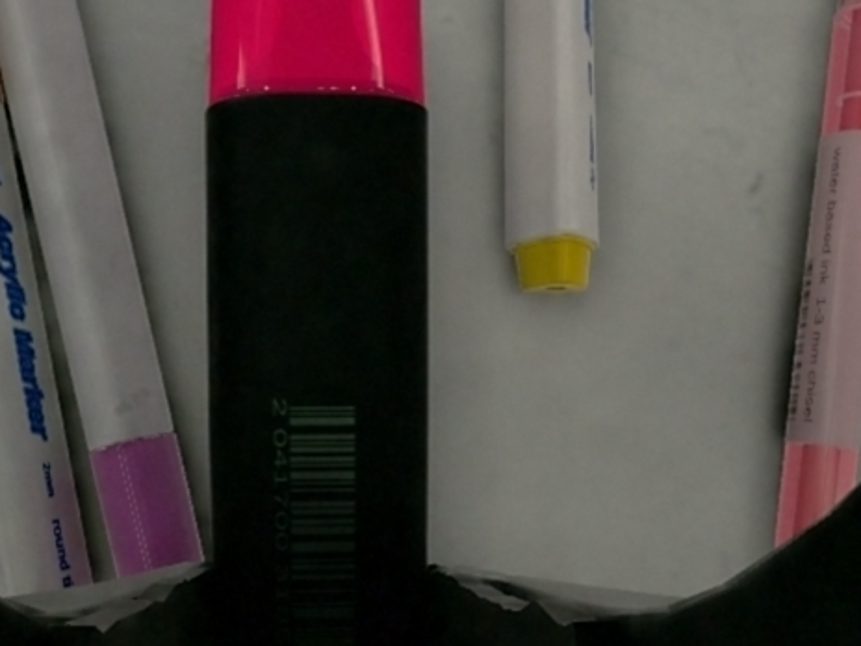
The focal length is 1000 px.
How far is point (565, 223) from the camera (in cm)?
14.6
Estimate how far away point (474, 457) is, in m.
0.156
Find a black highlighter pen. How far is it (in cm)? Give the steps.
Location: (344, 225)
Opposite edges: (207, 417), (430, 415)
Size in the image = √((430 − 207)² + (417 − 415)²) = 223 px
True size ≈ 2.6 cm
Distance = focal length × true size ÷ size in the image = 1000 × 2.6 ÷ 223 = 11.7 cm
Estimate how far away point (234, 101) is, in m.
0.117
